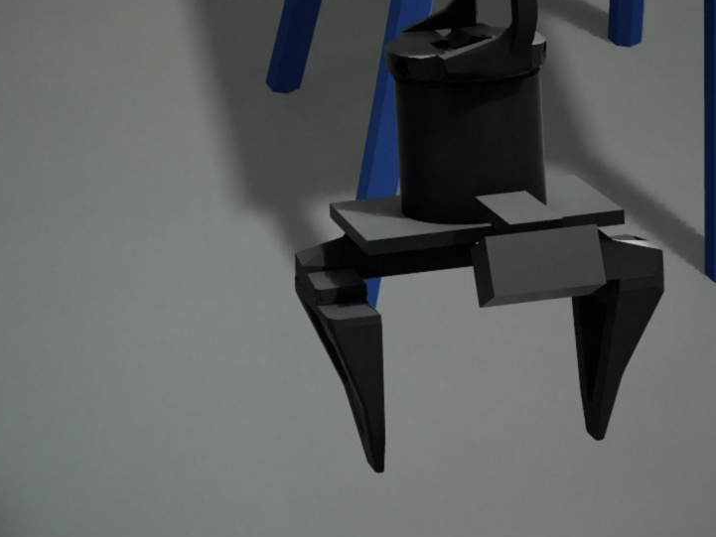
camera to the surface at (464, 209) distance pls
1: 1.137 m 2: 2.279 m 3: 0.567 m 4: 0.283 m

1

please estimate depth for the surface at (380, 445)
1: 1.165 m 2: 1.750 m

1

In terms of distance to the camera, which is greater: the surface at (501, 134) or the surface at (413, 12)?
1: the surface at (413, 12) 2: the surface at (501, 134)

1

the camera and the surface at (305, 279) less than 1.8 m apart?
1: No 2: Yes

2

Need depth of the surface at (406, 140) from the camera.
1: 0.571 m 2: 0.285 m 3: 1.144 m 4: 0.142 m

3

